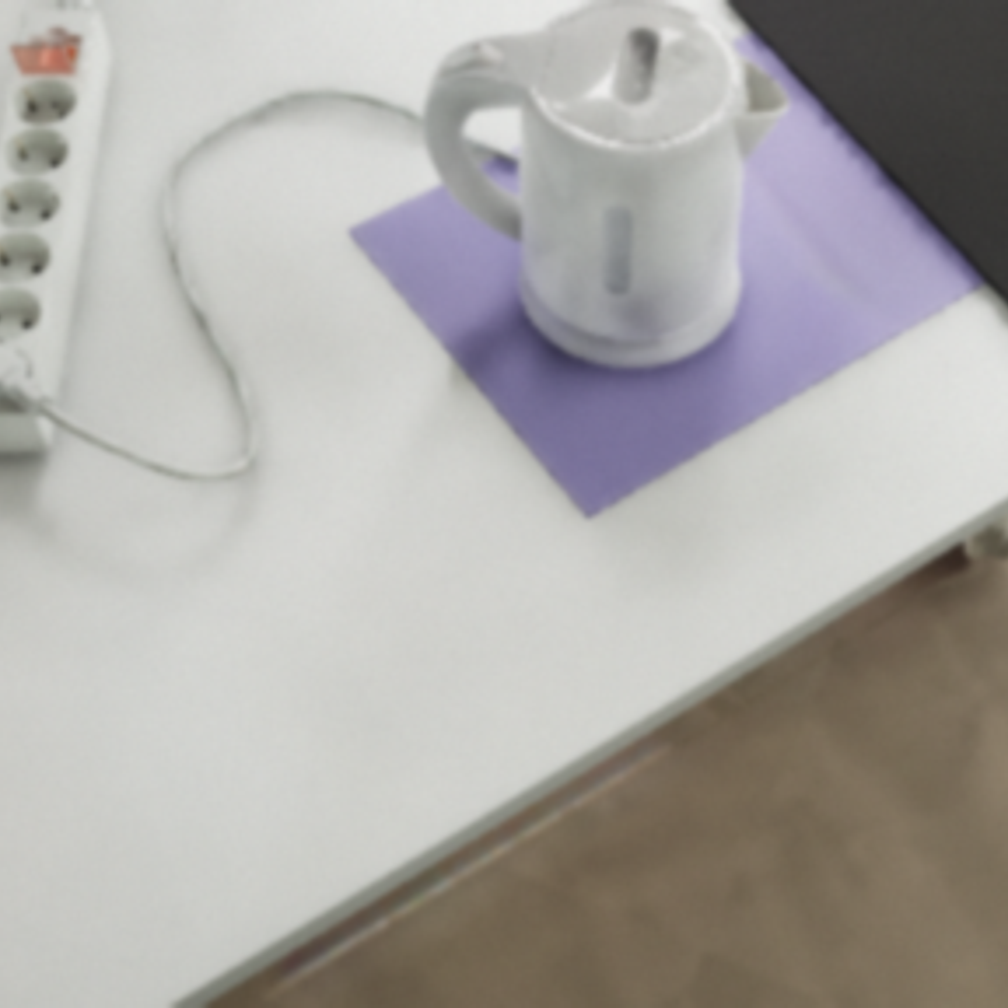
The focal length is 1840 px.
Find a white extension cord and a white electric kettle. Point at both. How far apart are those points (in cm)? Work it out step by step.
White extension cord: pixel (15, 253), depth ≈ 109.5 cm
White electric kettle: pixel (621, 99), depth ≈ 99.3 cm
Difference across the image ≈ 37.4 cm
Depth difference = 109.5 - 99.3 = 10.2 cm
Straight-line distance = sqrt(difference across the image^2 + depth difference^2) = sqrt(37.4^2 + 10.2^2) = 38.8 cm
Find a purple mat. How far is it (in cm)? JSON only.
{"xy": [806, 306], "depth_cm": 114.4}
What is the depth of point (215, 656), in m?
0.987
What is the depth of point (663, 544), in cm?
104.5
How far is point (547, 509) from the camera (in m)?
1.053
